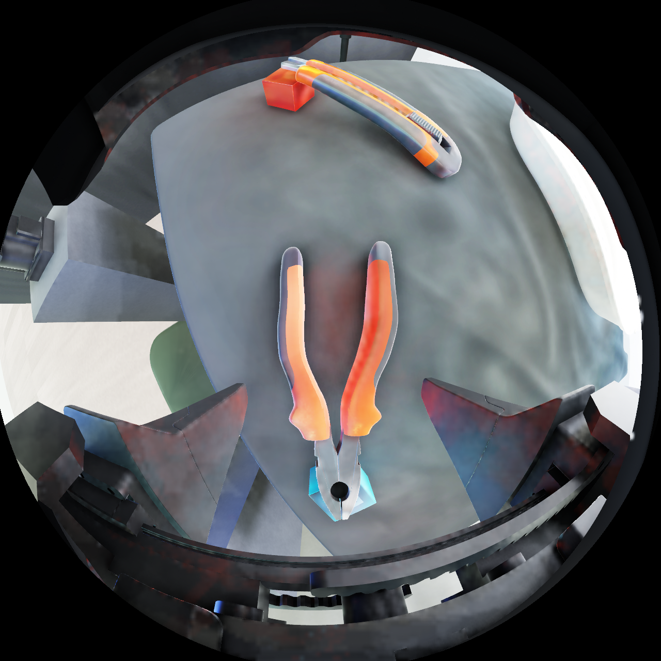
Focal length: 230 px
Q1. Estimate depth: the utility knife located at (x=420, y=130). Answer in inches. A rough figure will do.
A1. ~4 in

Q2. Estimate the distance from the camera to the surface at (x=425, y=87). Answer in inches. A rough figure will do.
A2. ~5 in

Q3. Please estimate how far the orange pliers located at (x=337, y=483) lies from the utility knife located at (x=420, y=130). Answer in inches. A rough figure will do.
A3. ~9 in

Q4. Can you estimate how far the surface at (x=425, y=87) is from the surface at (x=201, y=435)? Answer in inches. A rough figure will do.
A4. ~13 in

